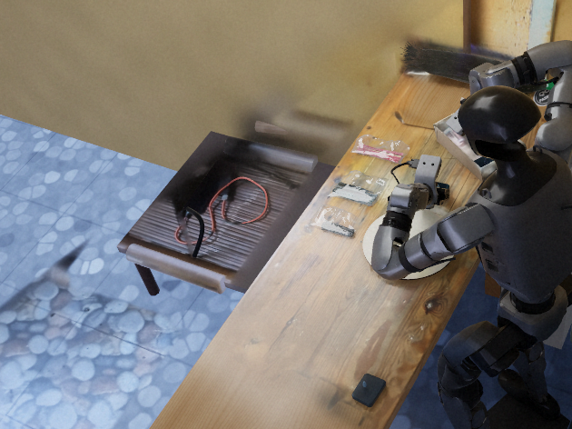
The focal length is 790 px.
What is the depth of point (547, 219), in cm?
153.0
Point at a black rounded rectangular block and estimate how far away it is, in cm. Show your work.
Position in the image: (368, 393)
Edges: (360, 403), (377, 377)
Size in pixels = sqrt((377 - 360)^2 + (403 - 377)^2) = 31 px
Physical size: about 6.4 cm
Depth = focal length * physical size / size in pixels = 790 * 6.4 / 31 = 163.1 cm
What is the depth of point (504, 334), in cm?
175.2
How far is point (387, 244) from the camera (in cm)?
164.8
